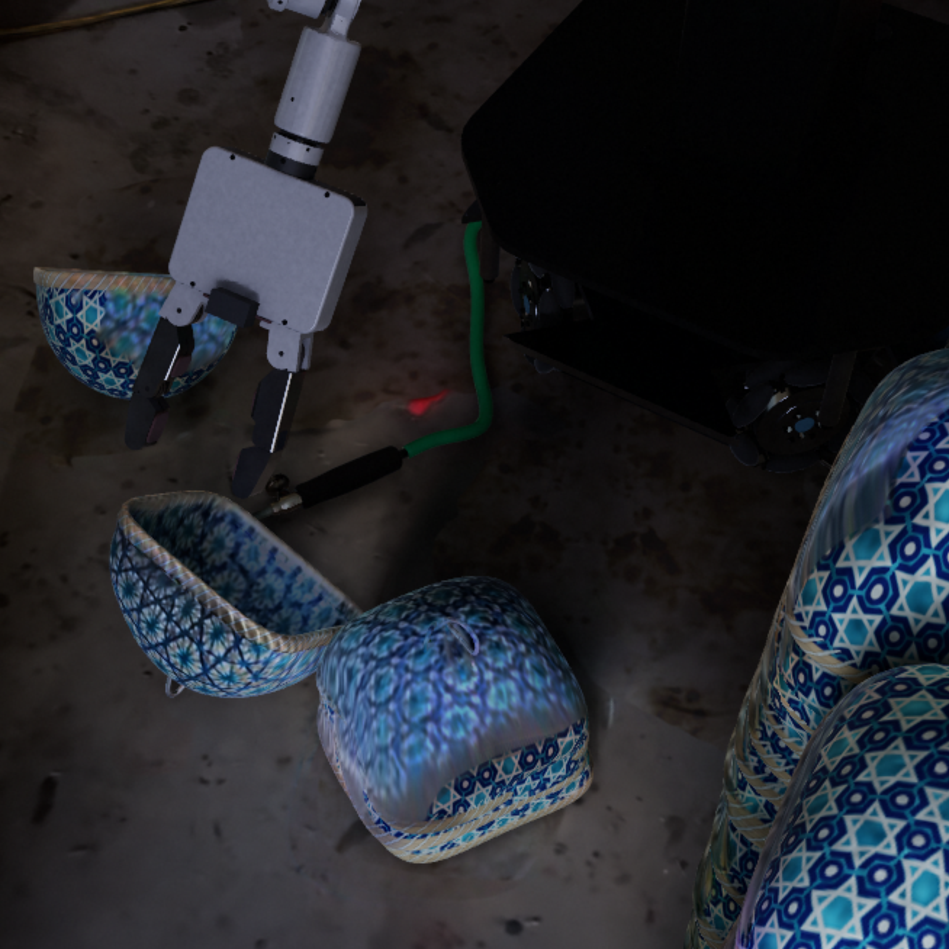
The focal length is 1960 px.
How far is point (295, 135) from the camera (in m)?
1.73
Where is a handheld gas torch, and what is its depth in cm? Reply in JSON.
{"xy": [335, 485], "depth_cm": 200.7}
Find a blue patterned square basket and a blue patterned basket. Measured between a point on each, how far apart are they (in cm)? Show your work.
Blue patterned square basket: pixel (203, 553), depth ~ 194.2 cm
Blue patterned basket: pixel (463, 727), depth ~ 168.1 cm
Difference across the image ~ 28.4 cm
Depth difference = 194.2 - 168.1 = 26.1 cm
Total distance = sqrt(difference across the image**2 + depth difference**2) = sqrt(28.4**2 + 26.1**2) = 38.6 cm
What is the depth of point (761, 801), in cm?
128.3
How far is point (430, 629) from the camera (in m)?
1.70
